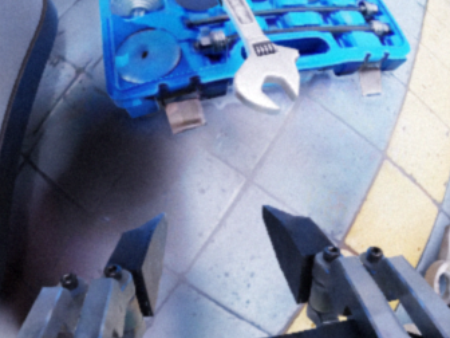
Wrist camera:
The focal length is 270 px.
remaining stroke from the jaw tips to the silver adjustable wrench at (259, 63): 0.096 metres
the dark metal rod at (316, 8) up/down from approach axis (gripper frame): Up: 0.217 metres
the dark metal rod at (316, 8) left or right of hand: Right
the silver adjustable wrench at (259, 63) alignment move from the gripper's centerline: Right: 0.042 metres, up: 0.089 metres
